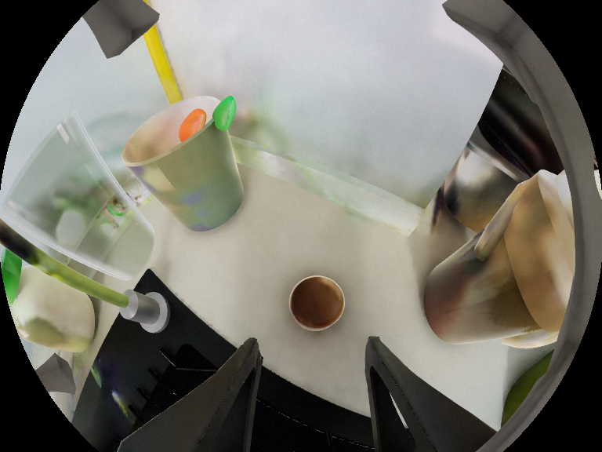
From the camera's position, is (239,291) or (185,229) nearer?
(239,291)

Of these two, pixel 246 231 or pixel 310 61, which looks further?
pixel 246 231

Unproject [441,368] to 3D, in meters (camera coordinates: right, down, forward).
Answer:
(0.103, 0.104, 0.103)

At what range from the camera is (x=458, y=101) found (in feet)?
0.228

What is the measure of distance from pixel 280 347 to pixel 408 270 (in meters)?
0.110

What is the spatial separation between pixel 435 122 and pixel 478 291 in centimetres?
9.0

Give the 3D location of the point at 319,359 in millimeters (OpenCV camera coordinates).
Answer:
(12, 87, 117)

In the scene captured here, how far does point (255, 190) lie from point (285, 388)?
0.543 feet

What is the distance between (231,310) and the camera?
0.136m

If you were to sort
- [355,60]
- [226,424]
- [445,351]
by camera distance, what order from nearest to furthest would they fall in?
[226,424] < [355,60] < [445,351]

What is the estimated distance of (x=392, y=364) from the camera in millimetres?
60

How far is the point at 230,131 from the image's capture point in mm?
187

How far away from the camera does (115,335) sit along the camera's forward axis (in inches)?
4.56

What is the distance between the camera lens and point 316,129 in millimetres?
137

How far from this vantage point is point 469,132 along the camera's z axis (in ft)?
0.252

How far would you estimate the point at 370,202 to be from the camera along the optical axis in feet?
0.509

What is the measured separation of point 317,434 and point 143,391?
248 mm
